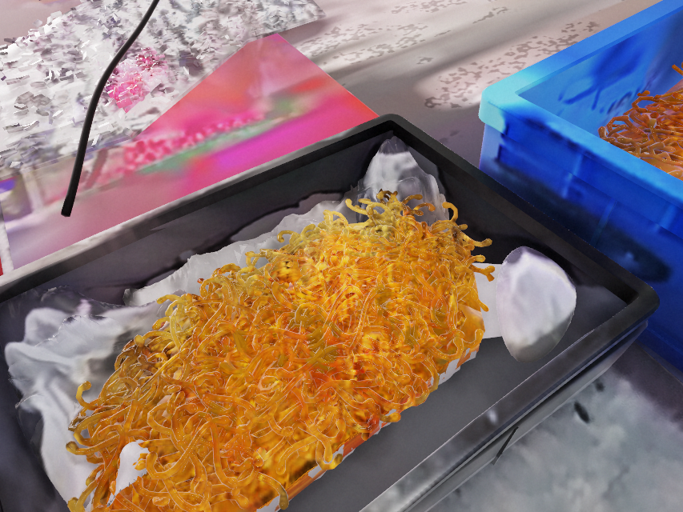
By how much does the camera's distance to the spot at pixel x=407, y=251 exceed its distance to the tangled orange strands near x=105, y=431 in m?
0.096 m
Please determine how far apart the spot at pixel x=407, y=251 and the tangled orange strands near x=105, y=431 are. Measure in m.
0.257 m
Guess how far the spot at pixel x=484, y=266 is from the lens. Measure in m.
0.410 m
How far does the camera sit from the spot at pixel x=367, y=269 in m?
0.406 m
